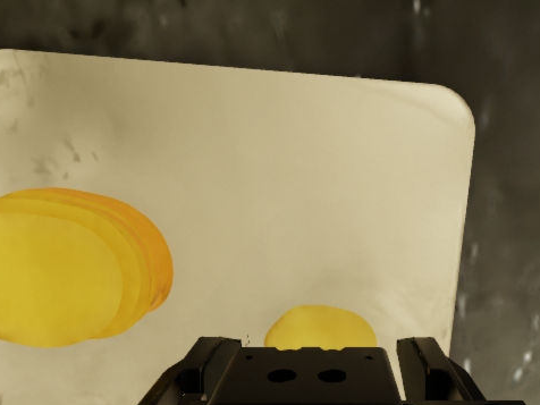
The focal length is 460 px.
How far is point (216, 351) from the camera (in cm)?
14.7
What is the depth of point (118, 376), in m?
0.199
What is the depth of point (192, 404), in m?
0.102
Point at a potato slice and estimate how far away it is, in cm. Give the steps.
Pixel: (58, 288)
Opposite edges: (44, 215), (44, 348)
Apparent size = 348 - 215 = 133 px
Physical size ≈ 4.6 cm
Distance = focal length * physical size / apparent size = 460 * 4.6 / 133 = 15.9 cm
